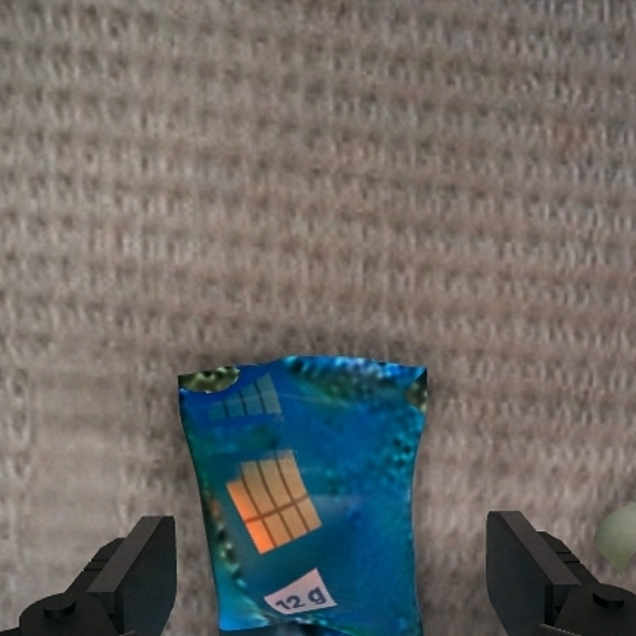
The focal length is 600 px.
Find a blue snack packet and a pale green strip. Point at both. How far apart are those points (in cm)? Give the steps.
Blue snack packet: at (293, 423), depth ≈ 15.7 cm
Pale green strip: at (624, 543), depth ≈ 16.0 cm
Gap across the image ≈ 9.3 cm
Depth gap = 16.0 - 15.7 = 0.3 cm
Straight-line distance = √(gap across the image² + depth gap²) = √(9.3² + 0.3²) = 9.3 cm
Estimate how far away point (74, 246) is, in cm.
16.6
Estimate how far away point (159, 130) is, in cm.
16.4
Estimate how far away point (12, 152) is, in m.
0.16
